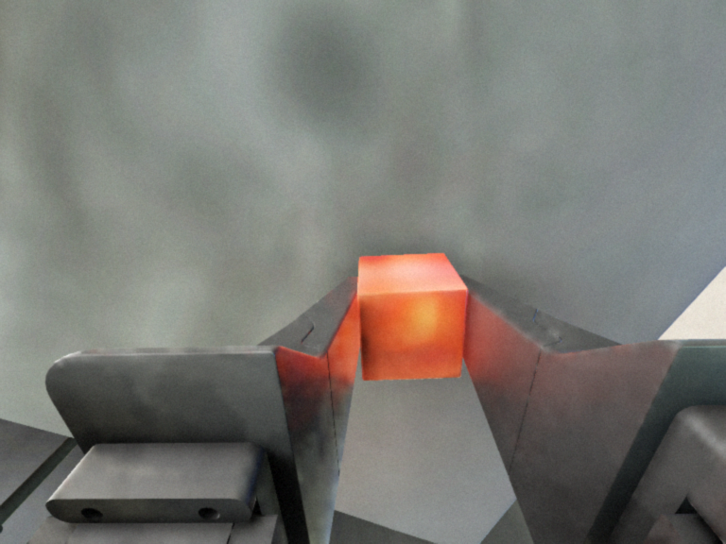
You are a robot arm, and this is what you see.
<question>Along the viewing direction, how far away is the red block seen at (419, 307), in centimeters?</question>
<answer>8.9</answer>
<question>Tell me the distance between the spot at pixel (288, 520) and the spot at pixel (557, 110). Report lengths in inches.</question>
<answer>5.6</answer>
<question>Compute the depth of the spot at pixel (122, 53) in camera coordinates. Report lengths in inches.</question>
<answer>4.4</answer>
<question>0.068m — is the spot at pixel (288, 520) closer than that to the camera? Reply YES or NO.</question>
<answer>YES</answer>
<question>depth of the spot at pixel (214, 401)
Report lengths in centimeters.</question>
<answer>4.0</answer>
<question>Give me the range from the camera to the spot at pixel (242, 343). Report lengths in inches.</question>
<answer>6.1</answer>
